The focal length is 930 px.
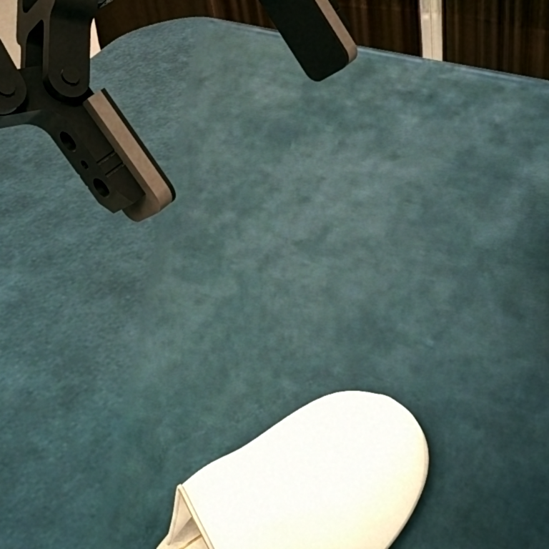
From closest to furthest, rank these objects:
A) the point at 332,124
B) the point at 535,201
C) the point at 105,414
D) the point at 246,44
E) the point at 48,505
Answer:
the point at 48,505 < the point at 105,414 < the point at 535,201 < the point at 332,124 < the point at 246,44

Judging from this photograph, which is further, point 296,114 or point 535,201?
point 296,114

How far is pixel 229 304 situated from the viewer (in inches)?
25.91

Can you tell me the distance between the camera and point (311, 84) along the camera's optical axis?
86.4 cm

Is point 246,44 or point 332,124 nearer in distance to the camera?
point 332,124

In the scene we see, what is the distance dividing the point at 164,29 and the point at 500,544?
2.244ft

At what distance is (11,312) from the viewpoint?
686 millimetres

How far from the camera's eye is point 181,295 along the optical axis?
0.67 meters

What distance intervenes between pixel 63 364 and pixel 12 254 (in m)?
0.14

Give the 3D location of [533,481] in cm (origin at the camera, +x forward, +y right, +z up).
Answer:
(51.5, 14.4, -11.5)

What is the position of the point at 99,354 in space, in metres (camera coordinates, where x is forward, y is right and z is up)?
(0.639, -0.120, -0.055)

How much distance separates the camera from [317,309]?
0.64 meters

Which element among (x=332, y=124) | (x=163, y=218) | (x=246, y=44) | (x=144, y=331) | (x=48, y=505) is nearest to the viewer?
(x=48, y=505)

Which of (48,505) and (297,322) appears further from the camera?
(297,322)

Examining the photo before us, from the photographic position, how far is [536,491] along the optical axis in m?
0.51

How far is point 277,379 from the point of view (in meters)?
0.60

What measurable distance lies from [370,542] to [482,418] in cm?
11.1

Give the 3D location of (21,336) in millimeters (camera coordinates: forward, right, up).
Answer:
(664, -181, -44)

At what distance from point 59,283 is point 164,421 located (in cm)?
17.2

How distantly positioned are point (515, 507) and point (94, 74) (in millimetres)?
630

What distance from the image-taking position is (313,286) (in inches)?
25.96

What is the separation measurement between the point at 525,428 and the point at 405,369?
0.276ft

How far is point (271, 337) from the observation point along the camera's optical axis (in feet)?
2.06
